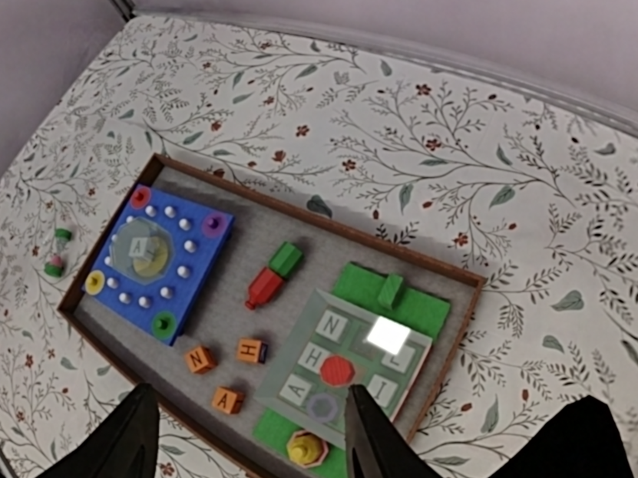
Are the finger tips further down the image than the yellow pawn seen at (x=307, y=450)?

no

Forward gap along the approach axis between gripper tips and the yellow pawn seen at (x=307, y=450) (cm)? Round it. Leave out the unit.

9

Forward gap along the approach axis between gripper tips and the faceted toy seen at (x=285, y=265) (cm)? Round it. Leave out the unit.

23

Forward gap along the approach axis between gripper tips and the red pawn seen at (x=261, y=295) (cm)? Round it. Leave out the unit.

22

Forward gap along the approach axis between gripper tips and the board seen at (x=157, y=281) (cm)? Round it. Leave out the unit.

25

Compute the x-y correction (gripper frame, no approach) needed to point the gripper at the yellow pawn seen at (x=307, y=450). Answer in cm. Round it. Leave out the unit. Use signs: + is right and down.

3, 19

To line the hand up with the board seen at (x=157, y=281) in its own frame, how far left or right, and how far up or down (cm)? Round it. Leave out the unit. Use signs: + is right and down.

-10, 15

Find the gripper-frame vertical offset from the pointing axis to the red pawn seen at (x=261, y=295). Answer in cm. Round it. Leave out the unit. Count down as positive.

14

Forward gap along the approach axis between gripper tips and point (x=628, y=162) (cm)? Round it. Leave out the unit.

22

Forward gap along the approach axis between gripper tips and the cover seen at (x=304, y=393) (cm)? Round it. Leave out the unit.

11

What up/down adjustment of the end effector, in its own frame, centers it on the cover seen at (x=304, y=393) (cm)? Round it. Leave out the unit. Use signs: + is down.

15

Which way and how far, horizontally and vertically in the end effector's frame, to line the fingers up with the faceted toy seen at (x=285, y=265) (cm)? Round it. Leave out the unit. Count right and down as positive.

2, 12

